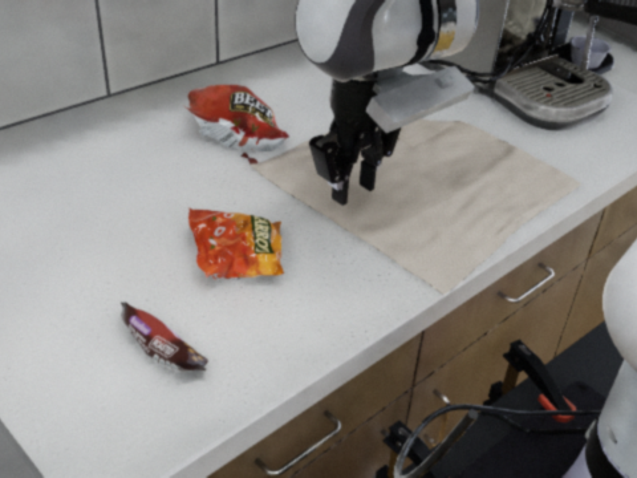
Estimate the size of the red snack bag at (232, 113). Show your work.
True span ≈ 15.4 cm
Edges: (188, 93), (285, 139)
Span in the image = √((285 - 188)² + (139 - 93)²) = 107 px
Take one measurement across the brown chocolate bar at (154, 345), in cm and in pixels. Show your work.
True span ≈ 3.4 cm
Edges: (147, 355), (169, 328)
Span in the image = √((169 - 147)² + (355 - 328)²) = 35 px
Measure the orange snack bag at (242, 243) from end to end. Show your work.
True span ≈ 9.6 cm
Edges: (196, 243), (281, 243)
Span in the image = 281 - 196 = 85 px
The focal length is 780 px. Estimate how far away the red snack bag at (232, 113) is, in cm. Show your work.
Distance from the camera = focal length · true span / span in the image = 780 · 15.4 / 107 = 112.3 cm
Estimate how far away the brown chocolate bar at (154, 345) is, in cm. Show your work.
Distance from the camera = focal length · true span / span in the image = 780 · 3.4 / 35 = 75.8 cm
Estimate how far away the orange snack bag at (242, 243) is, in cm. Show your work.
Distance from the camera = focal length · true span / span in the image = 780 · 9.6 / 85 = 88.1 cm
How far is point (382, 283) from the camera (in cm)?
92.7
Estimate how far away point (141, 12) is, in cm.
116.6
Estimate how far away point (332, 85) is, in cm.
89.6
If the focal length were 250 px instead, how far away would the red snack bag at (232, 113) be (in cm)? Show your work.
Distance from the camera = focal length · true span / span in the image = 250 · 15.4 / 107 = 36.0 cm
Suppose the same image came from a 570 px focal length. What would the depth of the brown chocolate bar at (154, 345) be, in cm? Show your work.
Distance from the camera = focal length · true span / span in the image = 570 · 3.4 / 35 = 55.4 cm
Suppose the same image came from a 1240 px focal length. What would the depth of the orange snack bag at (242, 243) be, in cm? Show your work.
Distance from the camera = focal length · true span / span in the image = 1240 · 9.6 / 85 = 140.0 cm
